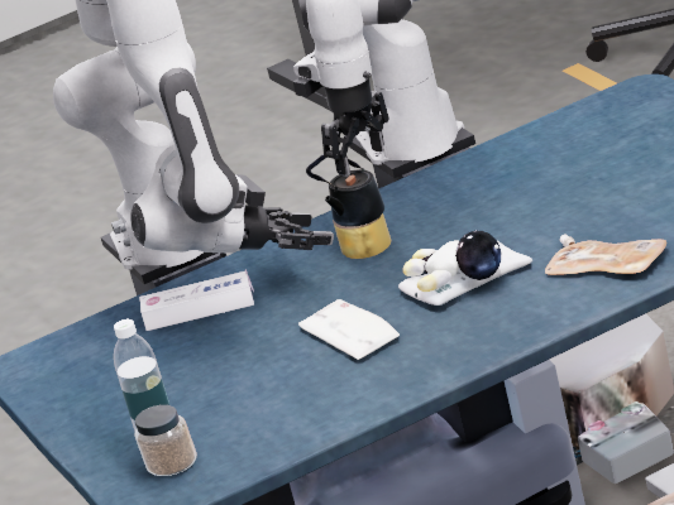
camera-to-long white box at pixel column 229, row 298 distance (m): 4.37
camera range to the white packet at pixel column 348, row 323 (m): 4.22
viewer distance to the black kettle at pixel column 367, row 202 (m): 4.40
